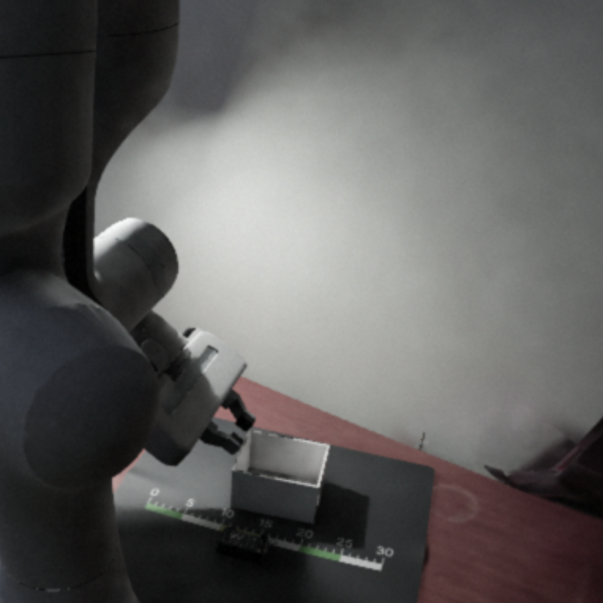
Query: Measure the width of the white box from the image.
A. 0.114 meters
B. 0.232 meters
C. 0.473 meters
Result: A
